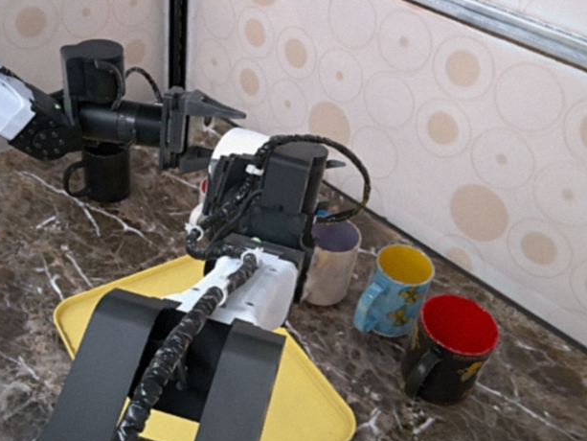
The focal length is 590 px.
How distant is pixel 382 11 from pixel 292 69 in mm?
249

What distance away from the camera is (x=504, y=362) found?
88.3cm

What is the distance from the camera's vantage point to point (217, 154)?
0.743 metres

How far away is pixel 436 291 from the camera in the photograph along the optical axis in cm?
97.7

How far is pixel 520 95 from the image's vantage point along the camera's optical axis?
868mm

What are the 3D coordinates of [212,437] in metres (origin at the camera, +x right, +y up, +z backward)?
(-0.035, -0.094, -0.261)

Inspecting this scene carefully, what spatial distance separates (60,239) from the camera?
94.9 cm

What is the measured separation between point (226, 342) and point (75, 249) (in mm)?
733

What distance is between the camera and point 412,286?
31.95 inches

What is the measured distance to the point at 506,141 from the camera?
916 mm

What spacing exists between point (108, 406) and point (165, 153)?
52.2 cm

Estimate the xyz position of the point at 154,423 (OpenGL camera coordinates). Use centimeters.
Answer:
(-16.9, -24.5, -73.0)

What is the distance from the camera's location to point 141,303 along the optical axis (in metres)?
0.285
